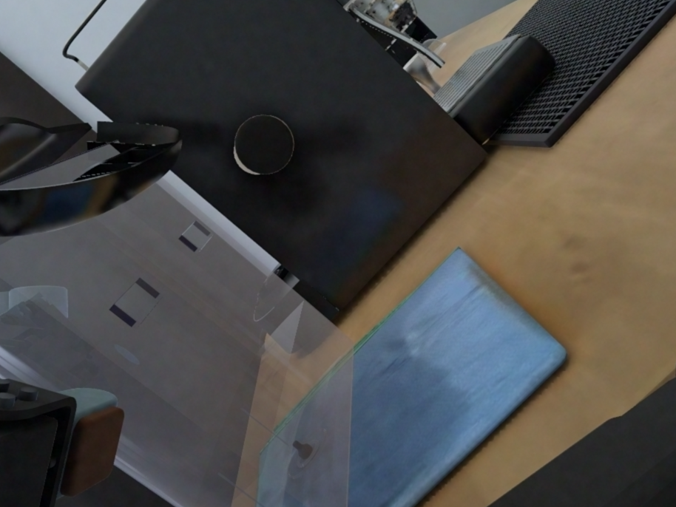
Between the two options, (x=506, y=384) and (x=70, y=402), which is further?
(x=506, y=384)

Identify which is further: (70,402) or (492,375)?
(492,375)

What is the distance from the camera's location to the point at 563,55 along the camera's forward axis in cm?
52.4

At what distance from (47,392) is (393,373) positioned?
236 mm

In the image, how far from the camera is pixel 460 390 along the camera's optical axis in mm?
278

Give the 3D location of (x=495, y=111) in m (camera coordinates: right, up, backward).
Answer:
(0.129, 0.116, -0.501)

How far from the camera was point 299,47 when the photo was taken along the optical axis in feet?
1.551

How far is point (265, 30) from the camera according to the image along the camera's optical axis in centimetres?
46.8

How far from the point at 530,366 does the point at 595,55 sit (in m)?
0.307

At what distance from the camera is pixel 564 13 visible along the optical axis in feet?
2.078

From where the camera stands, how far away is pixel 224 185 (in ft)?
1.617

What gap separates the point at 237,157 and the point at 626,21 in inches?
12.17

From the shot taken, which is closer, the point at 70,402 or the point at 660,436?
the point at 660,436

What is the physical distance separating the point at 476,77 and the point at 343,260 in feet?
0.632

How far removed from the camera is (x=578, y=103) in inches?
16.15

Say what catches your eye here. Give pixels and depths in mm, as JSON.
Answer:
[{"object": "black coffee machine", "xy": [333, 170], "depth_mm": 497}, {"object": "blue cleaning cloth", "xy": [455, 359], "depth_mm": 303}]

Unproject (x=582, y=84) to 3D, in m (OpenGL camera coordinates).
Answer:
(0.172, 0.119, -0.430)

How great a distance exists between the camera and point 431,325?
355 mm
